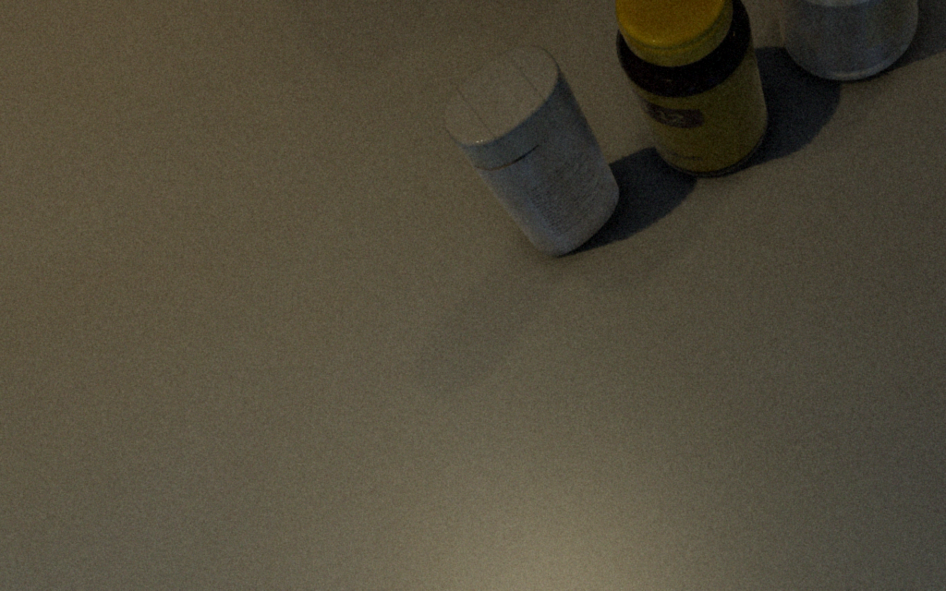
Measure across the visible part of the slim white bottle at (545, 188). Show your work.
True span: about 4.5 cm
Opposite edges: (508, 214), (602, 151)
Span in the image = sqrt((602 - 508)^2 + (214 - 151)^2) = 113 px
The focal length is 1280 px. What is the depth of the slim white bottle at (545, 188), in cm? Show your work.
Depth = focal length * true span / span in the image = 1280 * 4.5 / 113 = 51.0 cm
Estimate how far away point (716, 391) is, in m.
0.513
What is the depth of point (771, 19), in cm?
55.5
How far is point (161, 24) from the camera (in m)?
0.655
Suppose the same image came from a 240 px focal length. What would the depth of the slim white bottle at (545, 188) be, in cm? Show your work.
Depth = focal length * true span / span in the image = 240 * 4.5 / 113 = 9.6 cm
